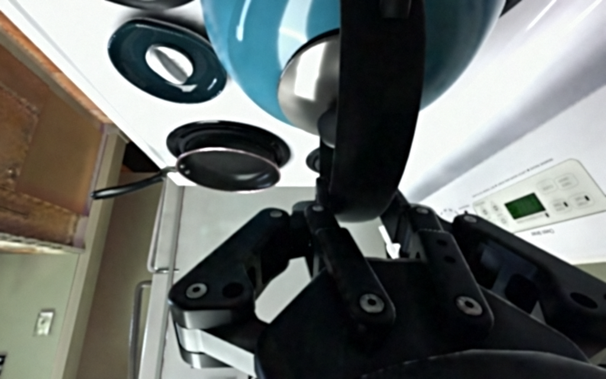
Break down the path from the hand to the white knob seen at (174, 58) into its three gripper-frame parts. Measure in centimeters. Use a full sentence.
I can touch the white knob seen at (174, 58) with my fingertips by moving 17.9 cm left, 7.5 cm up and 20.6 cm forward.

